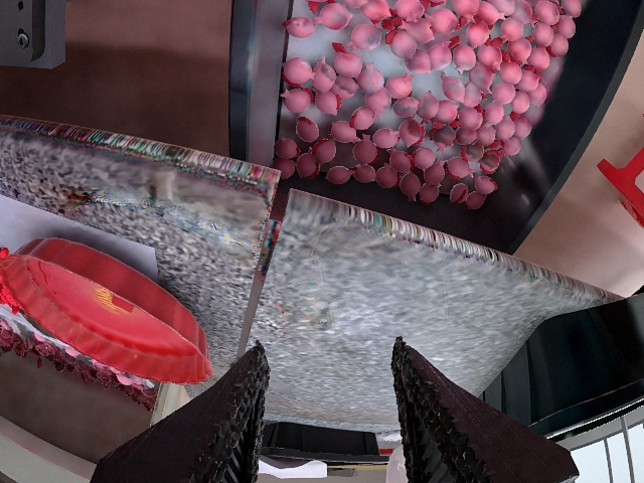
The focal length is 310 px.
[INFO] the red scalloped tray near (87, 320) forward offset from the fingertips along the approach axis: 16 cm
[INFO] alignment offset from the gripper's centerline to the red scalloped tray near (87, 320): 31 cm left / 14 cm down
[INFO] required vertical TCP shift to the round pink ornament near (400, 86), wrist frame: 11 cm up
